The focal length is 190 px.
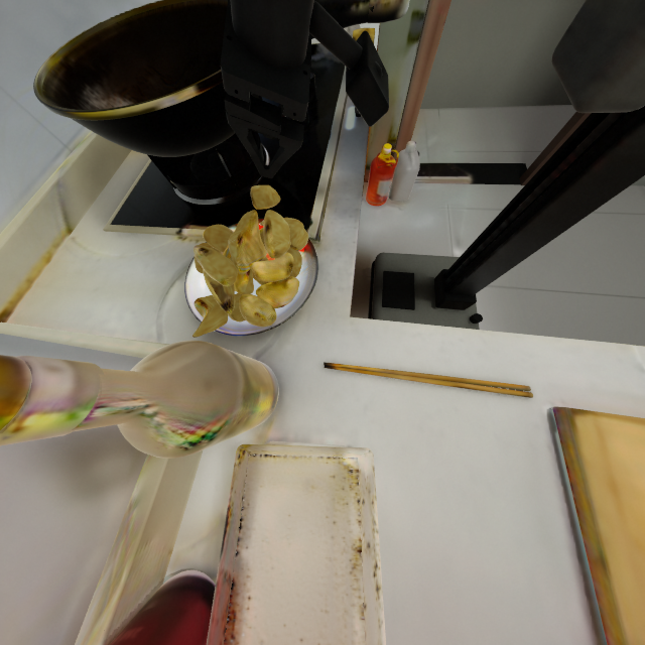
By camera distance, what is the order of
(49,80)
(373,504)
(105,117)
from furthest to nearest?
(49,80) > (105,117) > (373,504)

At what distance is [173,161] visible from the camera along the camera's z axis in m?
0.406

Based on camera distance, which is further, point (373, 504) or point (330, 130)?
point (330, 130)

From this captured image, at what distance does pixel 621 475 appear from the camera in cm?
18.6

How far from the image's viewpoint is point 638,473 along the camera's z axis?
7.32 inches

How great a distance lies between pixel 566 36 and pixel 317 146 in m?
0.404

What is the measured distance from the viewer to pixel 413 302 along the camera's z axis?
0.888m

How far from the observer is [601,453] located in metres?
0.193

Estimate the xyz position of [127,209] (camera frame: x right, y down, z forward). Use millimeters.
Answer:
(-401, -233, 391)

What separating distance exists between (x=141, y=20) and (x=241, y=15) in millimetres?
444

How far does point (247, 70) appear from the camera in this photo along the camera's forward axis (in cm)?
14.2

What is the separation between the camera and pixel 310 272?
0.944 ft

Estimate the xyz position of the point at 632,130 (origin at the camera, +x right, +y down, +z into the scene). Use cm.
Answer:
(49.1, -30.4, 30.2)

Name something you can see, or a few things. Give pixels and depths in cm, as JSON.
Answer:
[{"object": "orange bottle", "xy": [384, 174], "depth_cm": 116.9}, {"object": "white plastic jug", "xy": [408, 162], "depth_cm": 115.9}]

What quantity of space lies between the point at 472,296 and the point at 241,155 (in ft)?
3.016

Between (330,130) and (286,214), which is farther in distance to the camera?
(330,130)

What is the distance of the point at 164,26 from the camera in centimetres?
33.5

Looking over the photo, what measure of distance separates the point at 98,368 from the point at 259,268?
189 millimetres
